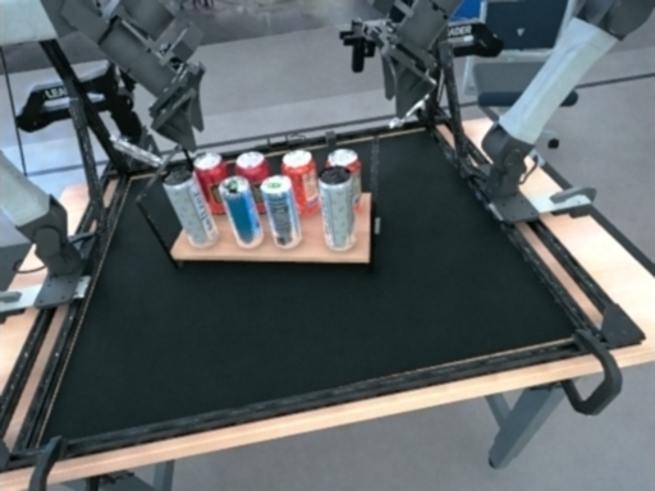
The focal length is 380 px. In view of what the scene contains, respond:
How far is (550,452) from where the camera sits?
48.49 inches

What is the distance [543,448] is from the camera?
1.241 meters

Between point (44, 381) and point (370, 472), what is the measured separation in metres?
1.001

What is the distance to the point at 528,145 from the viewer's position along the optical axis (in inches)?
28.42

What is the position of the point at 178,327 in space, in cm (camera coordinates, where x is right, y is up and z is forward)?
(-26.6, -14.7, 68.2)

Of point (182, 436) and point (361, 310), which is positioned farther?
point (361, 310)

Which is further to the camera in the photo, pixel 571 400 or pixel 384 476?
pixel 384 476

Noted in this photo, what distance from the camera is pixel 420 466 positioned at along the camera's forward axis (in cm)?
123.6

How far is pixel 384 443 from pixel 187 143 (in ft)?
3.727

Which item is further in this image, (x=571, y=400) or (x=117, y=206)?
(x=117, y=206)

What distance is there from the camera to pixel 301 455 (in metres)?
1.290

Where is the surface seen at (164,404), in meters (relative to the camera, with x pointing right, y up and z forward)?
(-0.248, -0.243, 0.583)

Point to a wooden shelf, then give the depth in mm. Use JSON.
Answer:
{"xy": [307, 223], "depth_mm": 788}

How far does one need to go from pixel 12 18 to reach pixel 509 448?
1372 millimetres

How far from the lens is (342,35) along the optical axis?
111.9 cm

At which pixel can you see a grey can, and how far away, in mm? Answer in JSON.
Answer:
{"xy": [204, 235], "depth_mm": 739}

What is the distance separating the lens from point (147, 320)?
0.700 meters

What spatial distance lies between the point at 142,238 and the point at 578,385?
59.32 inches

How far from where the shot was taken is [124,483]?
33.15 inches
